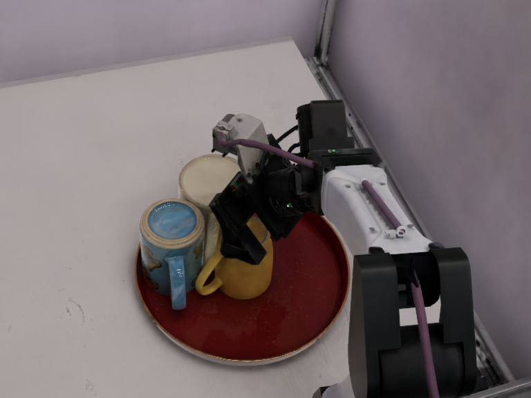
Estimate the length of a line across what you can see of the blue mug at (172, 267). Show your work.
Real size: about 14.6 cm
Opposite edges: (172, 198), (172, 306)
Size in the image = 306 - 198 = 108 px
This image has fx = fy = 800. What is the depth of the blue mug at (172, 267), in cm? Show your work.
Depth = focal length * real size / size in the image = 800 * 14.6 / 108 = 108.1 cm
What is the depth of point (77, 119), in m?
1.329
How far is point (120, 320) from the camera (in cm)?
108.8
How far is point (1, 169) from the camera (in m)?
1.246
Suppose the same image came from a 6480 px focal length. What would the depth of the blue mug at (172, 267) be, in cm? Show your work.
Depth = focal length * real size / size in the image = 6480 * 14.6 / 108 = 876.0 cm
